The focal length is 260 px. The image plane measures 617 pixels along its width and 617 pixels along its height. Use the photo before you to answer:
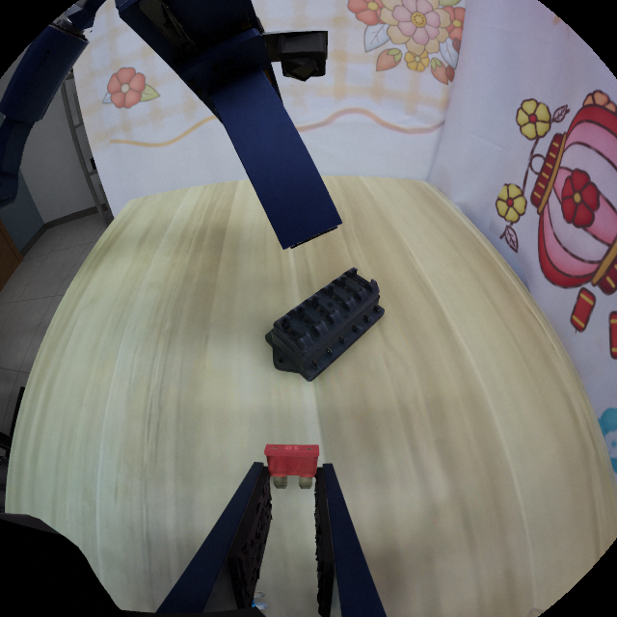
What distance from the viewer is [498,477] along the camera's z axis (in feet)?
0.431

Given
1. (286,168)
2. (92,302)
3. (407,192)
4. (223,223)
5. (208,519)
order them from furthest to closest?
(407,192), (223,223), (92,302), (208,519), (286,168)

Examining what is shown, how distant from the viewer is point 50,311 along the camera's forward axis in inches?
45.12

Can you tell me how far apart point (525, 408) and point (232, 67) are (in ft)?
1.009

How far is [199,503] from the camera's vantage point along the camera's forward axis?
0.126 m

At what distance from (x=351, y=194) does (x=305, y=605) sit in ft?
1.554

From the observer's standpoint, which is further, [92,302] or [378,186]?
[378,186]

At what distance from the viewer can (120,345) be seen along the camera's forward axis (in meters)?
0.200

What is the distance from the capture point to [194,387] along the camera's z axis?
0.181 m

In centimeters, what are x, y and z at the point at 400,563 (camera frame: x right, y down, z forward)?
(5.7, 15.7, 10.2)

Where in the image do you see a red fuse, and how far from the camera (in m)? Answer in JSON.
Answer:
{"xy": [276, 456], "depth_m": 0.082}

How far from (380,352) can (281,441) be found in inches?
4.03

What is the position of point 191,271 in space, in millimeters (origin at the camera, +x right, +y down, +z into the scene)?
(-126, -40, 264)

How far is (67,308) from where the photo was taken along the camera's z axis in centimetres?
22.6

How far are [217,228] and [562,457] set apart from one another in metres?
0.455

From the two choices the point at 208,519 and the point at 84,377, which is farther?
the point at 84,377

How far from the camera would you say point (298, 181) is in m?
0.099

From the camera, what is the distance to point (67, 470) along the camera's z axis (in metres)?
0.119
